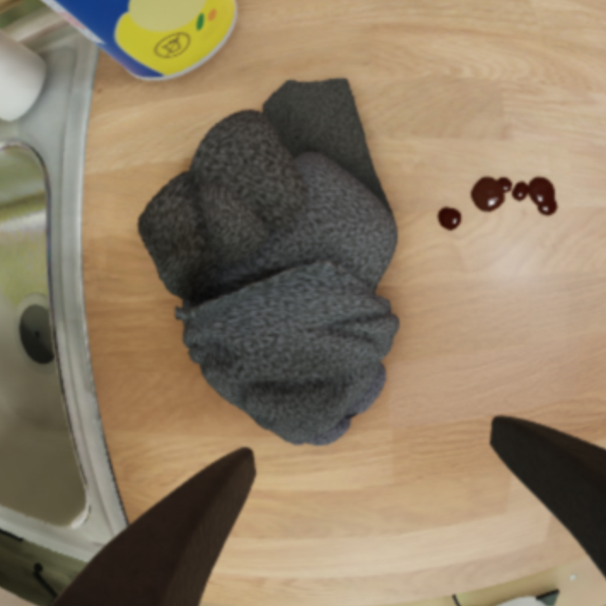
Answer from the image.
### Which is at less depth: pixel x=173, y=407 or pixel x=318, y=171? Use a full sentence.
Of pixel x=173, y=407 and pixel x=318, y=171, the one in front from the camera's view is pixel x=318, y=171.

### how far between pixel x=576, y=40 and the dark grey cloth at x=262, y=313
Use a full sentence.
As the crow flies, pixel x=576, y=40 to the dark grey cloth at x=262, y=313 is 34.5cm.

### Depth estimate for pixel x=379, y=535, please. Use a full sentence.
The camera is separated from pixel x=379, y=535 by 26.6cm.

### Camera distance of the dark grey cloth at x=262, y=313? Use a full sentence.
The z-distance from the camera to the dark grey cloth at x=262, y=313 is 20.1cm.

